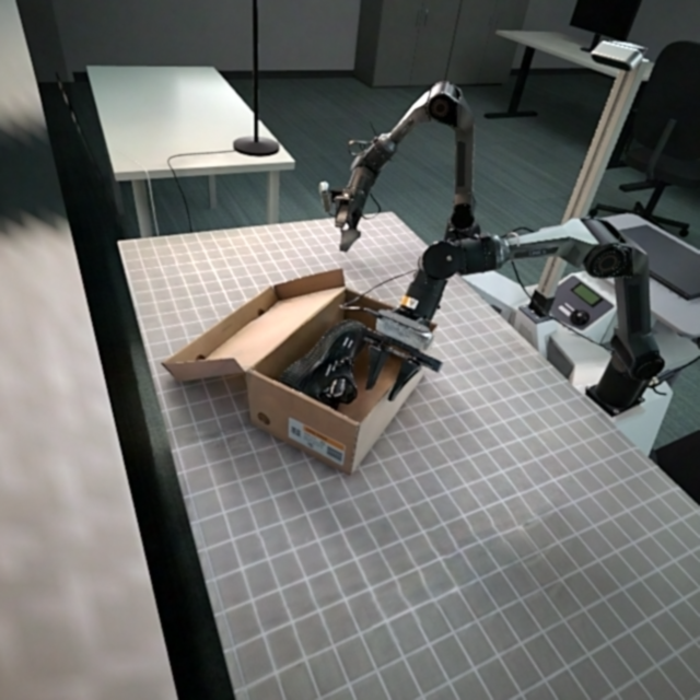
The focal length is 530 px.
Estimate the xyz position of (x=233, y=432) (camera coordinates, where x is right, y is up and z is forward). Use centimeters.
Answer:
(-20.4, -14.5, 92.5)

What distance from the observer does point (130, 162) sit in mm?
1733

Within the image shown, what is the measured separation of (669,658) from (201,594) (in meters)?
1.138

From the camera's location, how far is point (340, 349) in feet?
3.218

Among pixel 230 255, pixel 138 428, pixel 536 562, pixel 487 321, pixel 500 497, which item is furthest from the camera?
pixel 138 428

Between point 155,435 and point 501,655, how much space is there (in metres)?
1.439

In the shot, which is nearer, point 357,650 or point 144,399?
point 357,650

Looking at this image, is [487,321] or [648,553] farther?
[487,321]

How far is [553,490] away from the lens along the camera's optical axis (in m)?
0.903

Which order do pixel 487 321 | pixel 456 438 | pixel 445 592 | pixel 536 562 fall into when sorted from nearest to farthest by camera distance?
pixel 445 592 < pixel 536 562 < pixel 456 438 < pixel 487 321

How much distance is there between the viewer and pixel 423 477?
89.5 cm

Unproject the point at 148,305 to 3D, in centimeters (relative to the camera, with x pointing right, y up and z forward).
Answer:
(-44.7, 9.8, 117.0)

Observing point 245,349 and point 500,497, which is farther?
point 245,349

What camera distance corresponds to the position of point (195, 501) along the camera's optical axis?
32.08 inches

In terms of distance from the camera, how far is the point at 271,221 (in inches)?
80.65

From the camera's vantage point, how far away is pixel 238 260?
53.12 inches

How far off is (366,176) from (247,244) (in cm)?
36.2

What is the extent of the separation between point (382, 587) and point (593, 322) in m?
0.893

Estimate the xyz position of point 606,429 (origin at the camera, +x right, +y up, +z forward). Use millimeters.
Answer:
(500, -154, 1029)

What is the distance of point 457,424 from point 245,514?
42.4 cm

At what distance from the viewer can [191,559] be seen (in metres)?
1.513

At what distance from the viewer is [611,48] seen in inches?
35.82

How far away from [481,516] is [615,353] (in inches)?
17.69
